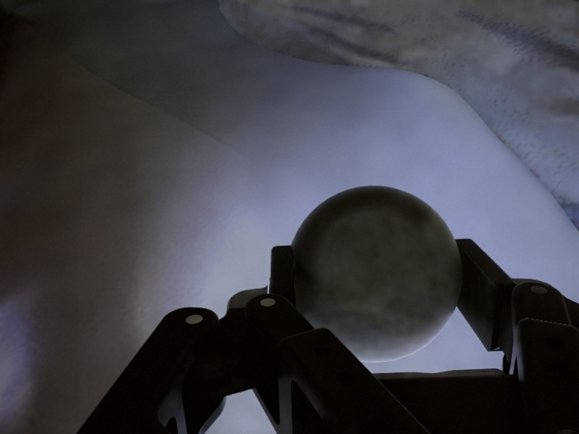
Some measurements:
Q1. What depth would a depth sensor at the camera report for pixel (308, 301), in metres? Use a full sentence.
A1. The camera is separated from pixel (308, 301) by 0.147 m.

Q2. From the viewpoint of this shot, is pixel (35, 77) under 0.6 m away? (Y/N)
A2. Y

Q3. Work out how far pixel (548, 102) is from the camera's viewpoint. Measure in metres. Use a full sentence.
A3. Pixel (548, 102) has a depth from the camera of 0.350 m.

